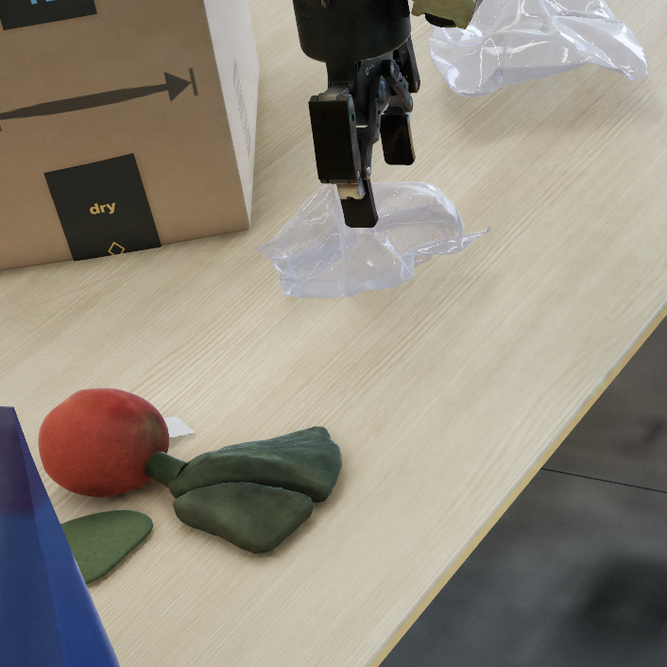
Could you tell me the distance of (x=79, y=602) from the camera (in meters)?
0.796

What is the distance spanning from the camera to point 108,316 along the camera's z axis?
1373 millimetres

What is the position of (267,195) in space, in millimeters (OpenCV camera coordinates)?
(-52, -110, 1506)

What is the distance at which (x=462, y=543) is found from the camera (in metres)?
1.070

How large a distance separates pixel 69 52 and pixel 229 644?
527 millimetres

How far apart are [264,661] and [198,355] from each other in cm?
33.9

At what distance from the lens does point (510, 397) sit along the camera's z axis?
3.914 ft

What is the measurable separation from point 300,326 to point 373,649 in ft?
1.176

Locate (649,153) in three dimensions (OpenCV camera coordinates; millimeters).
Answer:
(244, -139, 1458)

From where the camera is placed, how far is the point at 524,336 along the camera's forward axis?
49.36 inches

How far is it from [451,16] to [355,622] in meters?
0.377

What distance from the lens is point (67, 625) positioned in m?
0.788

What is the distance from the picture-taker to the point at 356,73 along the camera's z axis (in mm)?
1220

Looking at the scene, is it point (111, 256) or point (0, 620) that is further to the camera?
point (111, 256)

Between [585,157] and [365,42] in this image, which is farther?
[585,157]

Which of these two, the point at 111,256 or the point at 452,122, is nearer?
the point at 111,256

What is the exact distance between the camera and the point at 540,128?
153.1 centimetres
